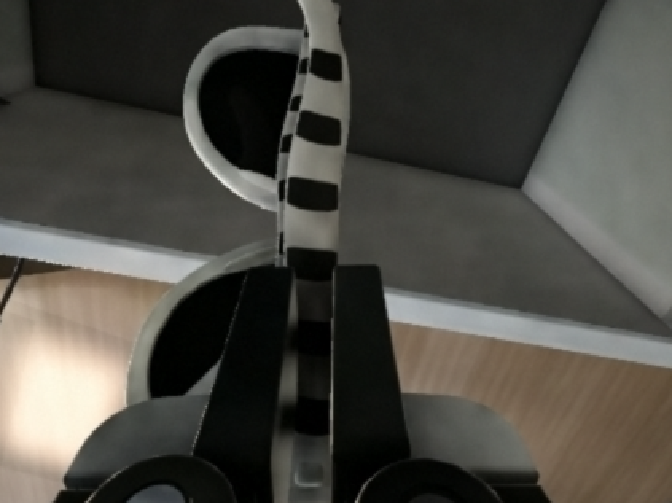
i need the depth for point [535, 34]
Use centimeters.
41 cm
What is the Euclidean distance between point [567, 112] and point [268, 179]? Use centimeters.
40 cm
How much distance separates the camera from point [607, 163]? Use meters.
0.36 m
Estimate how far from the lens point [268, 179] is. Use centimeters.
11 cm
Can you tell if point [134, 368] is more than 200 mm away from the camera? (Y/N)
N
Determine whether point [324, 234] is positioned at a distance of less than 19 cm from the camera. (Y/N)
Y
